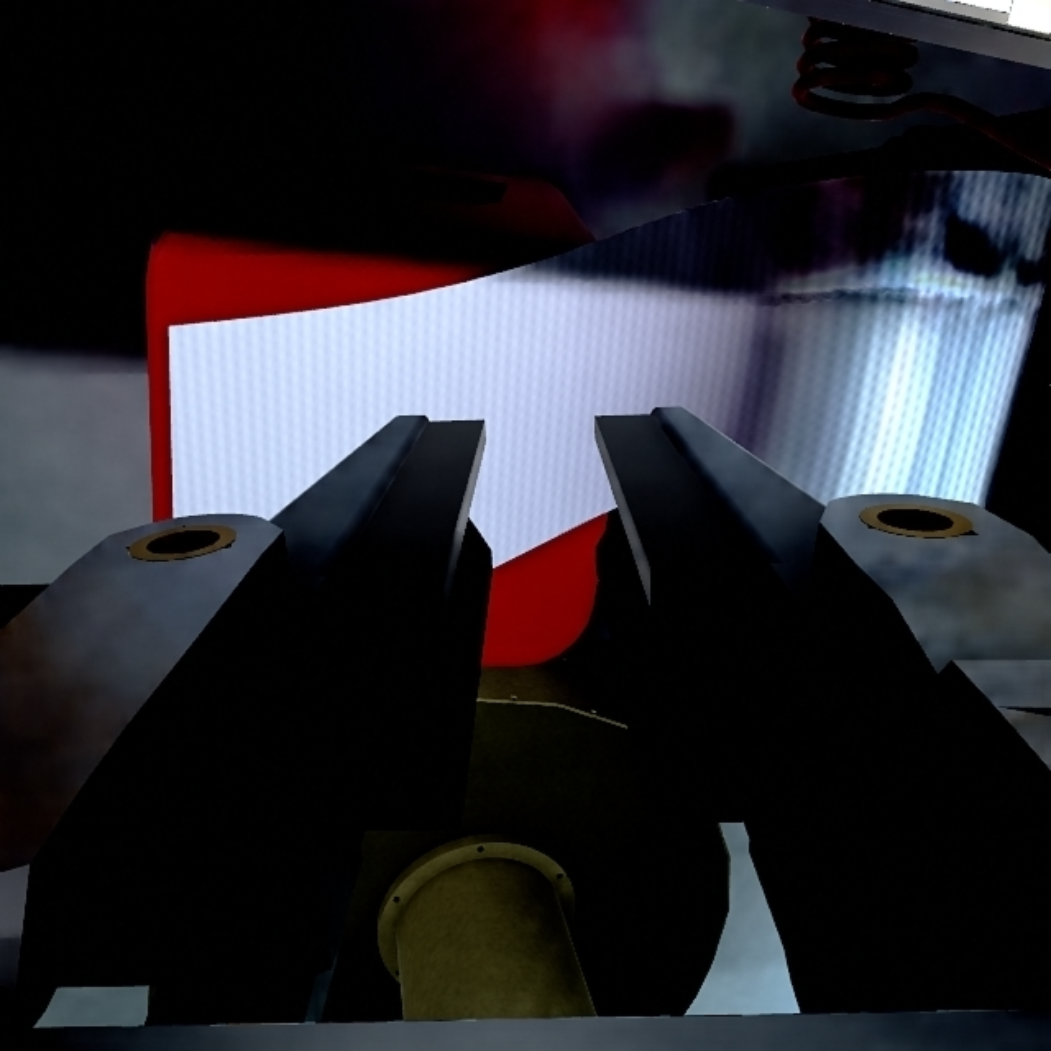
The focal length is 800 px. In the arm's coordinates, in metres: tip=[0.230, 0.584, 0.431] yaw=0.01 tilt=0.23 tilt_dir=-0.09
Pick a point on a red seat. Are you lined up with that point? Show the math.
Red seat: at (222, 207)
Going straight down, the gripper lands at: (383, 295)
Gap right in the picture ≈ -0.081 m
Gap up in the picture ≈ 0.051 m
Picture right, in the arm's axes = (cos(yaw), sin(yaw)) = (cos(0.01), sin(0.01)) = (1.000, 0.010)
Picture up, in the arm's axes = (-sin(yaw), cos(yaw)) = (-0.010, 1.000)
Move = gap right * picture right + gap up * picture up = -0.081 * (1.000, 0.010) + 0.051 * (-0.010, 1.000) = (-0.082, 0.050) m
New position = tip + move = (0.230, 0.584) + (-0.082, 0.050) = (0.148, 0.634) m
Length of the move = sqrt((-0.082)^2 + 0.050^2) = 0.096 m
Lined up (within 0.02 m)? 0.096 >= 0.02, so no
